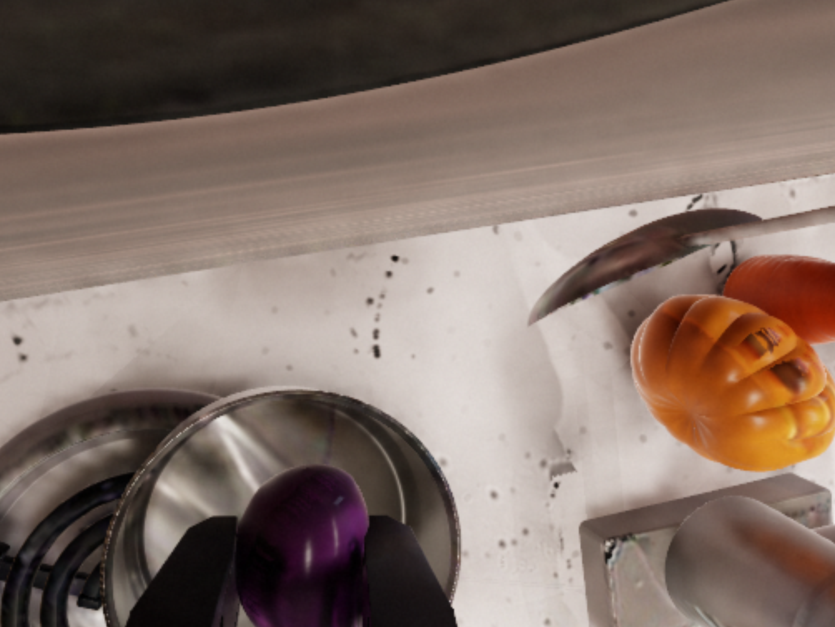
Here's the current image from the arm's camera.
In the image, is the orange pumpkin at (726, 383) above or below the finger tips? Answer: Above
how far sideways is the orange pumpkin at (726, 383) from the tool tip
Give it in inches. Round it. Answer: Right by 5 in
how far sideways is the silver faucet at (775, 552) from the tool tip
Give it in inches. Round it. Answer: Right by 5 in
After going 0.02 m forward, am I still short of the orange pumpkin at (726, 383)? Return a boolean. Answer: True
